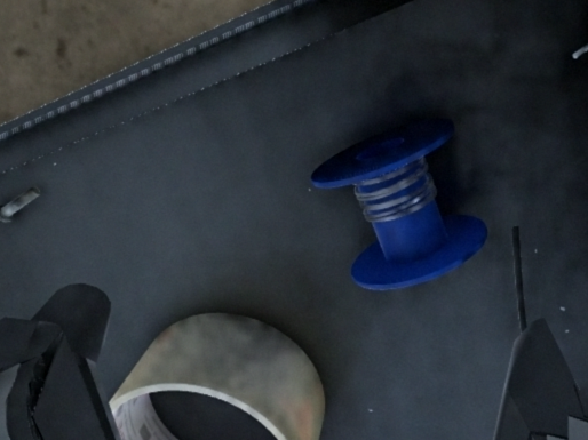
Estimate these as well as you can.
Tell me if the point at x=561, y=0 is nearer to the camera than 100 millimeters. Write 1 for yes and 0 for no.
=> 0
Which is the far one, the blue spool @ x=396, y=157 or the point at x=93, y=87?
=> blue spool @ x=396, y=157
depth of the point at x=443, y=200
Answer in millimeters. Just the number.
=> 221
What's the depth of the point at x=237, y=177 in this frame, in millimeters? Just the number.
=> 235
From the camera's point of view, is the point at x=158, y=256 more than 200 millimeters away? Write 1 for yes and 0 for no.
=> 1
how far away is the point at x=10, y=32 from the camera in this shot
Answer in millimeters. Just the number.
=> 238
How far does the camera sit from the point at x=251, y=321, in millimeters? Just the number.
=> 254
